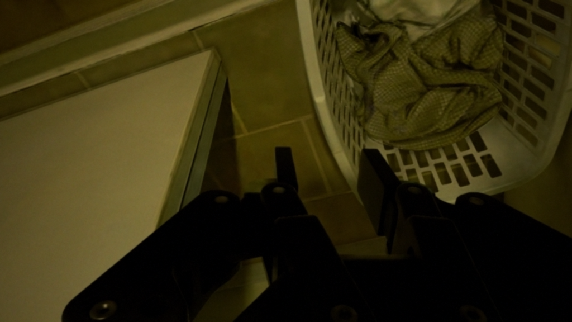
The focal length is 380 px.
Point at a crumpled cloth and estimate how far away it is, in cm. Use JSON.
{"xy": [411, 89], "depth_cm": 84.2}
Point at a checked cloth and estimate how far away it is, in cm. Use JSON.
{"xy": [482, 52], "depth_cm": 73.1}
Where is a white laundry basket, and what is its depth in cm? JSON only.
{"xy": [519, 151], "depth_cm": 80.4}
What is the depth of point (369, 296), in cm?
8.5
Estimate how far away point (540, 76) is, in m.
0.76
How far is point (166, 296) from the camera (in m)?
0.08
